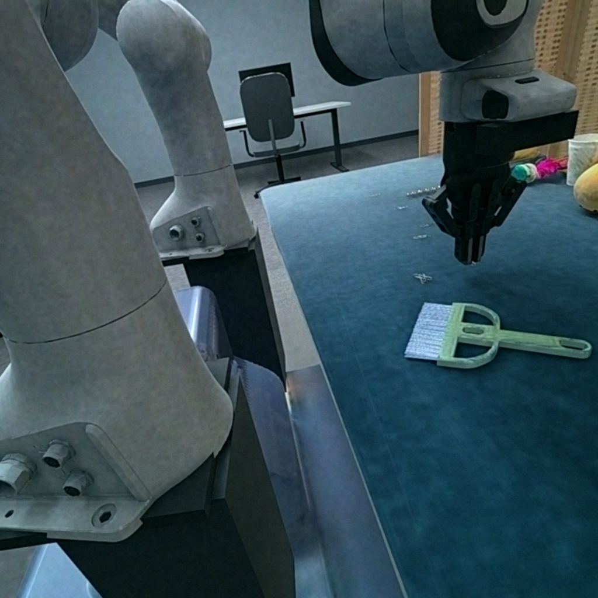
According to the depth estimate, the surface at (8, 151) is 173 millimeters from the camera.
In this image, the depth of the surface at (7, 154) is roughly 173 millimeters.
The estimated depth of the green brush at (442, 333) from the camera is 401 millimeters.
